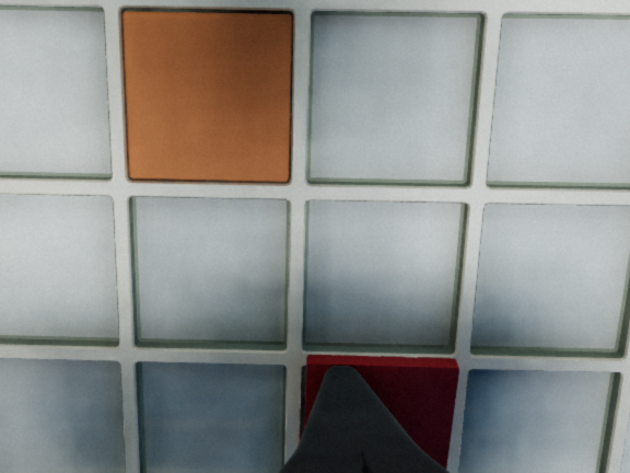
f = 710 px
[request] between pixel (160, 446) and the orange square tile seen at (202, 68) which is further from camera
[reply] pixel (160, 446)
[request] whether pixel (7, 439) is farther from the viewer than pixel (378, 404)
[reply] yes
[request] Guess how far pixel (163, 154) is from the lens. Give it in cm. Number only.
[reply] 11.4
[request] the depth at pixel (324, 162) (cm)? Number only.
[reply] 11.8
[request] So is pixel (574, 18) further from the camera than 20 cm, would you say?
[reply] no
